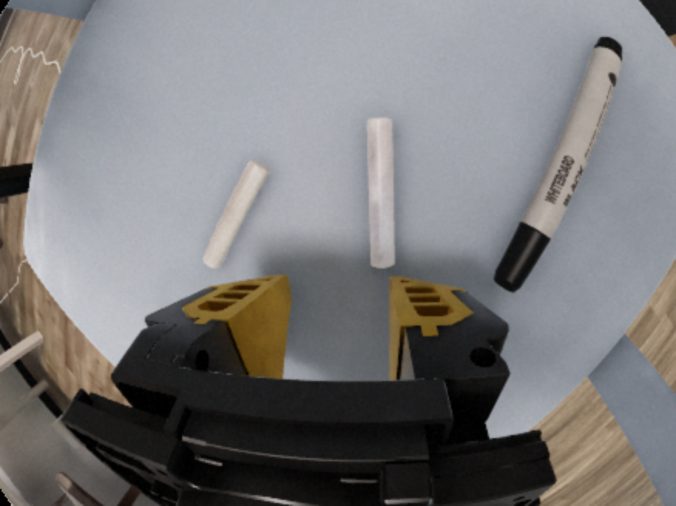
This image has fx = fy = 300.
[request] How far off are the gripper fingertips from the white cylindrical stick near (380, 190)?
A: 47 mm
B: 103 mm
[reply] A
[request] Which is closer, pixel (599, 14) or the white marker near (598, 99), to the gripper fingertips?
A: the white marker near (598, 99)
B: pixel (599, 14)
[reply] A
[request] Estimate the camera's range to pixel (286, 76).
A: 176 mm
B: 116 mm
[reply] B
[request] Pixel (315, 0): does the gripper go up or down in its camera picture to point straight at it?
A: up
B: down
[reply] A
